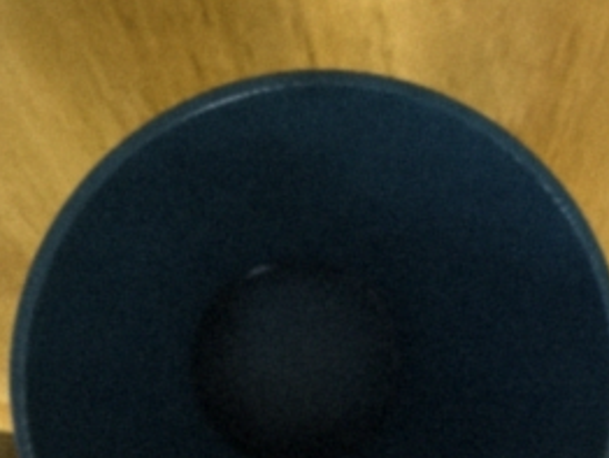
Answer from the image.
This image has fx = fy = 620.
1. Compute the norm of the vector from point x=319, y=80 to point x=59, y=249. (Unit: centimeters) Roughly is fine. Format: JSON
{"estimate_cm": 4}
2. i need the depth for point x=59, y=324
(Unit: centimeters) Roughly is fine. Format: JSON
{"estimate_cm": 8}
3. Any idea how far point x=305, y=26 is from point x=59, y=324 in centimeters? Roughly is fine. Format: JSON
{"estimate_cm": 11}
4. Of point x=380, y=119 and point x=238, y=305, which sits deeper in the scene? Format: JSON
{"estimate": "point x=238, y=305"}
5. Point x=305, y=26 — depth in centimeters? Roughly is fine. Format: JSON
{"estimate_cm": 16}
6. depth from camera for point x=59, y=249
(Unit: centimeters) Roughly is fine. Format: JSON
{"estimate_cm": 7}
